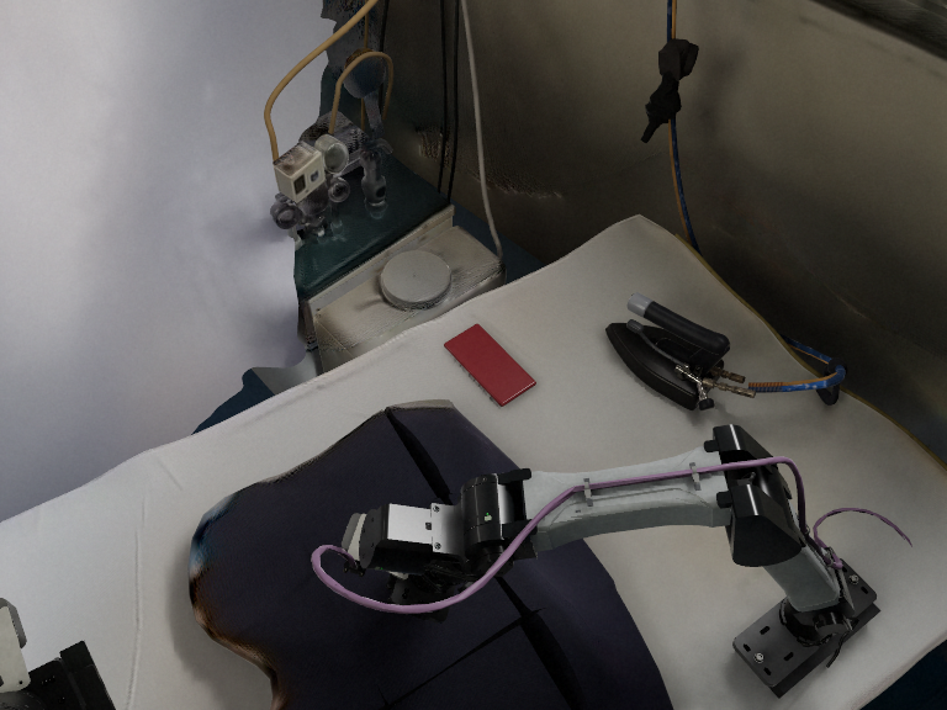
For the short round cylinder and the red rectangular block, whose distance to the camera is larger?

short round cylinder

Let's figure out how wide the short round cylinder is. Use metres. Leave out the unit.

0.13

